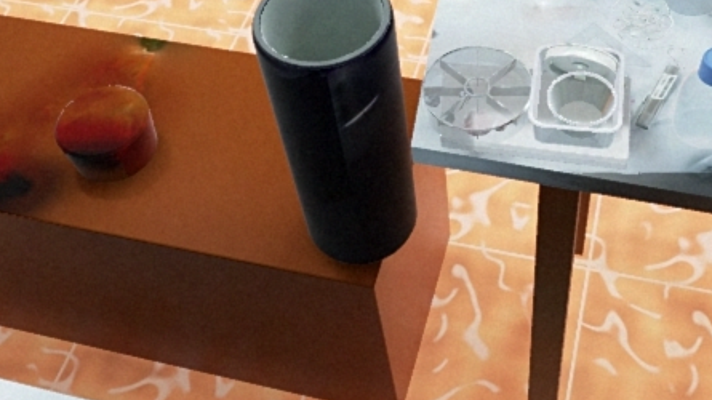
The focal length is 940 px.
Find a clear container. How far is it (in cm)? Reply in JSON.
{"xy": [584, 95], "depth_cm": 84.7}
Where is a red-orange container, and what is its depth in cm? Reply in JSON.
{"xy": [93, 141], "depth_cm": 121.7}
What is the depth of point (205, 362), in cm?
146.1
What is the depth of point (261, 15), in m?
0.928
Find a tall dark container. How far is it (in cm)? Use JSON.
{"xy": [341, 28], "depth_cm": 102.1}
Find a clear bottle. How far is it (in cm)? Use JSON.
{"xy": [700, 119], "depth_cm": 80.1}
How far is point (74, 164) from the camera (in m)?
1.235
